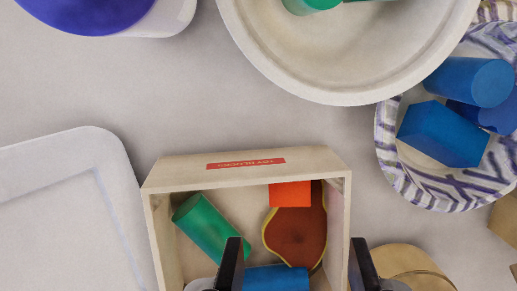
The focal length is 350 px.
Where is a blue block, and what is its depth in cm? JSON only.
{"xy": [499, 75], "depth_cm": 21.6}
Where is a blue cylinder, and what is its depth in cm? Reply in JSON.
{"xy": [294, 282], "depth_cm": 28.7}
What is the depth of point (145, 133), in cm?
25.7
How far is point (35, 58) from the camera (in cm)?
23.0
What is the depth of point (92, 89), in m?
0.242
